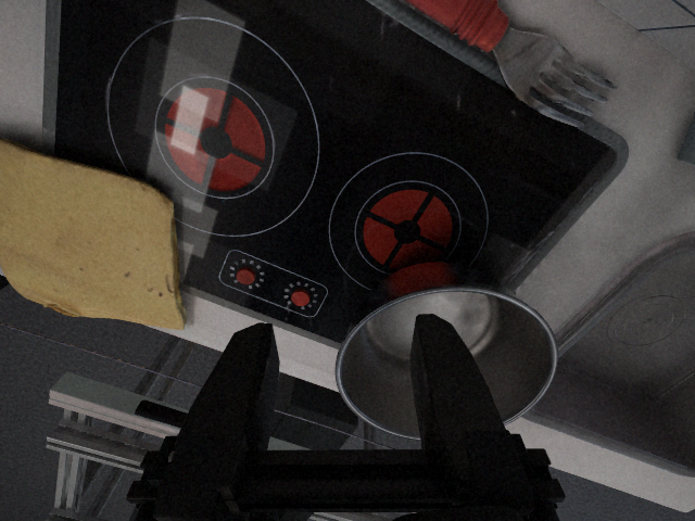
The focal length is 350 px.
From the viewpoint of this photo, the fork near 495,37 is 6 inches away.
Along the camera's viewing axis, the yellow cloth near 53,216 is 8 inches out.
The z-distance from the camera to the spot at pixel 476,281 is 7 inches.
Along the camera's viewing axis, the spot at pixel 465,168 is 7 inches out.
